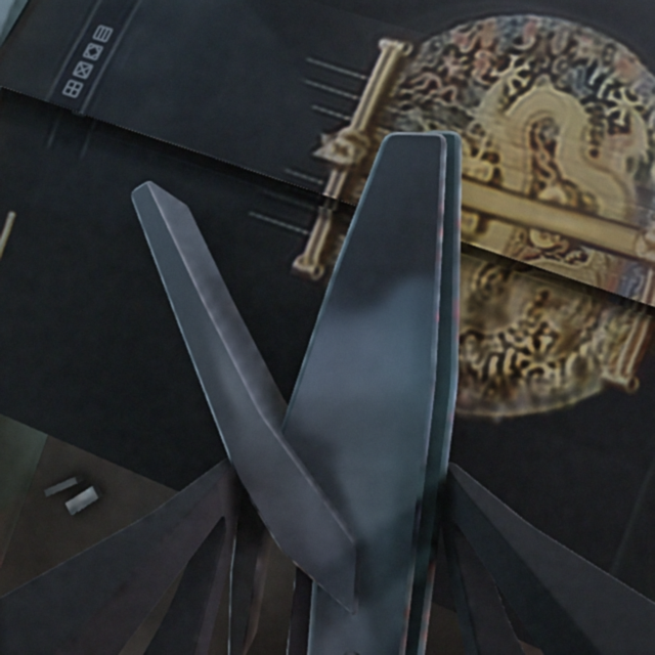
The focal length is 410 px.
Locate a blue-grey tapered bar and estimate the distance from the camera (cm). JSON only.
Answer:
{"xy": [310, 465], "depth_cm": 10.0}

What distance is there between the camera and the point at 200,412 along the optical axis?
0.157m

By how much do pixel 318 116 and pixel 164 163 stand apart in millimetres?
64

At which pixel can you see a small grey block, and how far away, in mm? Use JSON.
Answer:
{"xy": [84, 496], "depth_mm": 283}

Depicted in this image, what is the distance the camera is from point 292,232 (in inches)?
6.20

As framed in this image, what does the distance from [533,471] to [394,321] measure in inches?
3.55

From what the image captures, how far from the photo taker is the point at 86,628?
1.93 inches

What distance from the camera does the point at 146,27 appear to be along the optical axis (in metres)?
0.167

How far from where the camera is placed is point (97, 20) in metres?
0.168

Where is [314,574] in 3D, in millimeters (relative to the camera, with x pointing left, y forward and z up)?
(3, 97, -59)

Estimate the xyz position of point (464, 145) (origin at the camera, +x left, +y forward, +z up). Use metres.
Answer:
(-0.051, 0.151, 0.067)

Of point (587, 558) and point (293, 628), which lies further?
point (587, 558)

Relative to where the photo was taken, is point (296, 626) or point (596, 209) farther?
point (596, 209)

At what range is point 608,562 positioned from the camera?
14.0 cm

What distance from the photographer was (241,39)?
16.4 centimetres

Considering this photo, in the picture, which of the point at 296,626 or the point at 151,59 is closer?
the point at 296,626

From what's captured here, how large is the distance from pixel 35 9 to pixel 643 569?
0.316 meters

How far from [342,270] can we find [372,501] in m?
0.056

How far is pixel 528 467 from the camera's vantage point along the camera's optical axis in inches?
5.70
